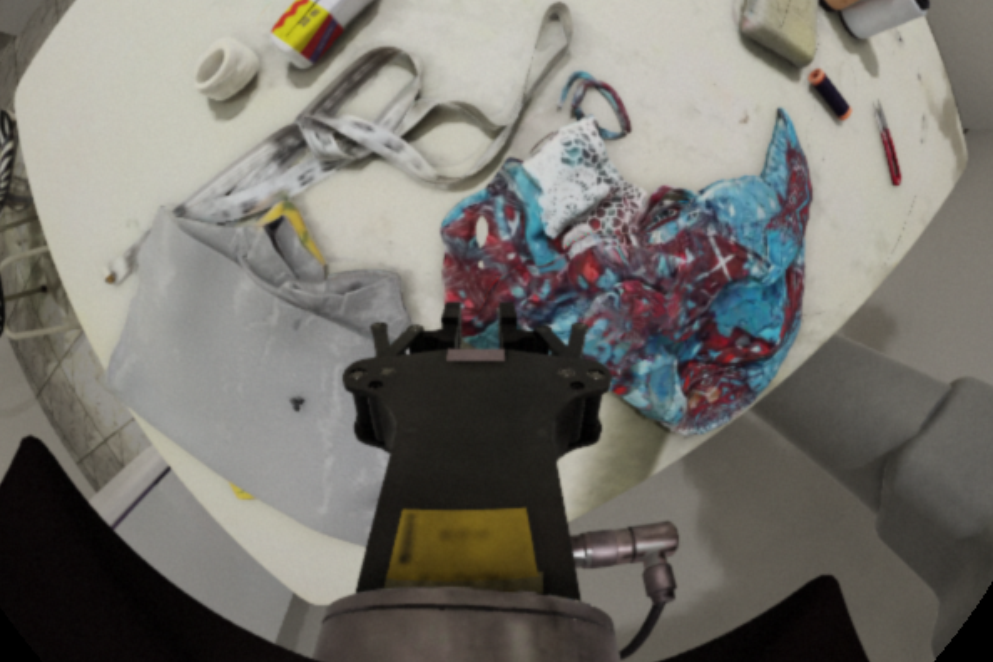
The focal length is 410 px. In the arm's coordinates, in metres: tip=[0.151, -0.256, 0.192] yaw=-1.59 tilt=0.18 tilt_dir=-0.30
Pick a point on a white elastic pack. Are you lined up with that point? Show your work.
White elastic pack: at (316, 9)
Spot straight below the gripper: (475, 279)
Error right in the image: about -0.111 m
Error up in the image: about 0.197 m
Image right, in the arm's axes = (cos(yaw), sin(yaw)) = (cos(-1.59), sin(-1.59)) = (-0.019, -1.000)
Image up, in the arm's axes = (-sin(yaw), cos(yaw)) = (1.000, -0.019)
Move = error right * image right + error up * image up = -0.111 * (-0.019, -1.000) + 0.197 * (1.000, -0.019) = (0.199, 0.107) m
Target = tip + move = (0.151, -0.256) + (0.199, 0.107) = (0.350, -0.149) m
Distance to move = sqrt(0.199^2 + 0.107^2) = 0.226 m
Lined up (within 0.02 m)? 0.226 >= 0.02, so no
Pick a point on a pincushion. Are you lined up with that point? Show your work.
Pincushion: at (771, 0)
Spot straight below the gripper: (475, 279)
Error right in the image: about 0.253 m
Error up in the image: about 0.247 m
Image right, in the arm's axes = (cos(yaw), sin(yaw)) = (cos(-1.59), sin(-1.59)) = (-0.019, -1.000)
Image up, in the arm's axes = (-sin(yaw), cos(yaw)) = (1.000, -0.019)
Move = error right * image right + error up * image up = 0.253 * (-0.019, -1.000) + 0.247 * (1.000, -0.019) = (0.242, -0.258) m
Target = tip + move = (0.151, -0.256) + (0.242, -0.258) = (0.393, -0.514) m
Distance to move = sqrt(0.242^2 + (-0.258)^2) = 0.354 m
Lined up (within 0.02 m)? 0.354 >= 0.02, so no
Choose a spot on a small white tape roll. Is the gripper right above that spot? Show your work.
Small white tape roll: at (228, 69)
Spot straight below the gripper: (475, 279)
Error right in the image: about -0.182 m
Error up in the image: about 0.163 m
Image right, in the arm's axes = (cos(yaw), sin(yaw)) = (cos(-1.59), sin(-1.59)) = (-0.019, -1.000)
Image up, in the arm's axes = (-sin(yaw), cos(yaw)) = (1.000, -0.019)
Move = error right * image right + error up * image up = -0.182 * (-0.019, -1.000) + 0.163 * (1.000, -0.019) = (0.166, 0.179) m
Target = tip + move = (0.151, -0.256) + (0.166, 0.179) = (0.317, -0.077) m
Distance to move = sqrt(0.166^2 + 0.179^2) = 0.244 m
Lined up (within 0.02 m)? 0.244 >= 0.02, so no
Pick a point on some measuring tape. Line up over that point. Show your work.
Measuring tape: at (256, 178)
Spot straight below the gripper: (475, 279)
Error right in the image: about -0.172 m
Error up in the image: about 0.081 m
Image right, in the arm's axes = (cos(yaw), sin(yaw)) = (cos(-1.59), sin(-1.59)) = (-0.019, -1.000)
Image up, in the arm's axes = (-sin(yaw), cos(yaw)) = (1.000, -0.019)
Move = error right * image right + error up * image up = -0.172 * (-0.019, -1.000) + 0.081 * (1.000, -0.019) = (0.084, 0.170) m
Target = tip + move = (0.151, -0.256) + (0.084, 0.170) = (0.235, -0.086) m
Distance to move = sqrt(0.084^2 + 0.170^2) = 0.190 m
Lined up to begin with (within 0.02 m)? 0.190 >= 0.02, so no
